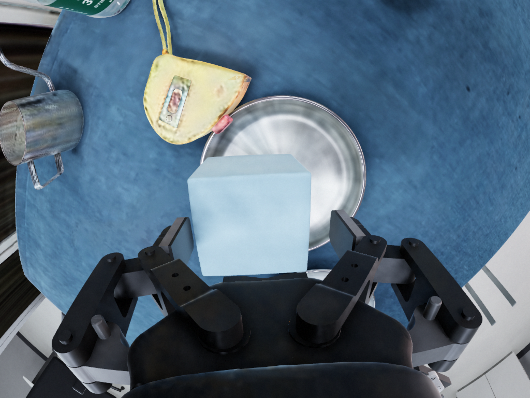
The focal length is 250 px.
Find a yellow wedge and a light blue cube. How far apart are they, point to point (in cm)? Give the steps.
Yellow wedge: pixel (186, 101), depth ≈ 16.0 cm
Light blue cube: pixel (256, 230), depth ≈ 14.5 cm
Offset across the image ≈ 10.1 cm
Depth offset = 16.0 − 14.5 = 1.5 cm
Distance = √(offset across the image² + depth offset²) = √(10.1² + 1.5²) = 10.2 cm
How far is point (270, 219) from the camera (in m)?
0.143
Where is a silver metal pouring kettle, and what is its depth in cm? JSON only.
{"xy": [51, 130], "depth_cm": 16.2}
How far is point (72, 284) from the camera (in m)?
0.309
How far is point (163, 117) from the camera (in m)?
0.164
